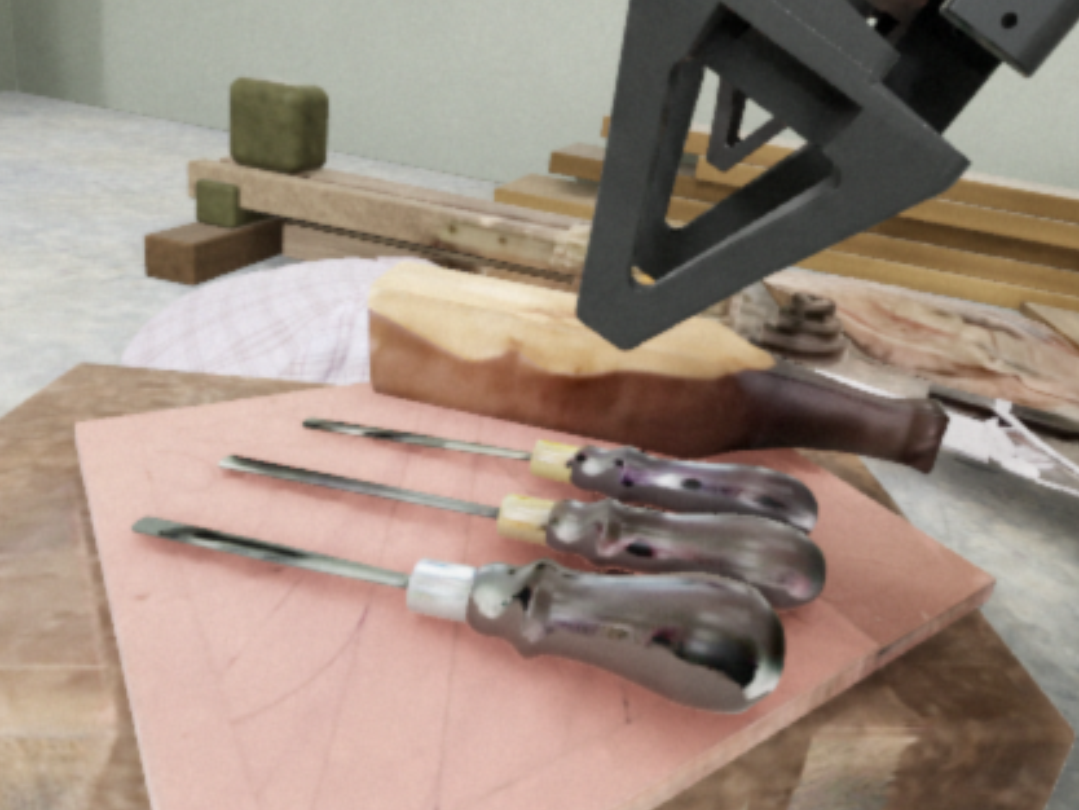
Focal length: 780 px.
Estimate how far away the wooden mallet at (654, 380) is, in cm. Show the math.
Physical size ≈ 30.1 cm
Opposite edges: (367, 323), (941, 438)
Apparent size = √((941 - 367)² + (438 - 323)²) = 585 px
Depth = focal length · physical size / apparent size = 780 · 30.1 / 585 = 40.1 cm
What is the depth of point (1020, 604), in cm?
59.1
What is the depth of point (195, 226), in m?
0.99
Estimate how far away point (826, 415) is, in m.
0.40
